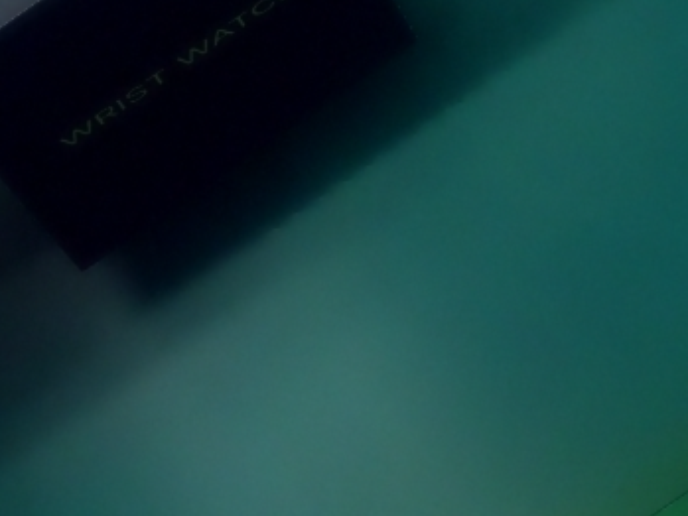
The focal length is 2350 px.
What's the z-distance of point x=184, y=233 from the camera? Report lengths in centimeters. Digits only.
54.9

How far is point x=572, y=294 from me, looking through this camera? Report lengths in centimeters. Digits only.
49.7

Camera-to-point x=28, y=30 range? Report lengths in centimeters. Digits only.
47.5

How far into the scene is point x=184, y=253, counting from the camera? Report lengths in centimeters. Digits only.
54.6

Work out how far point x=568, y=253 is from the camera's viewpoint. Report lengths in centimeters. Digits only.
50.3

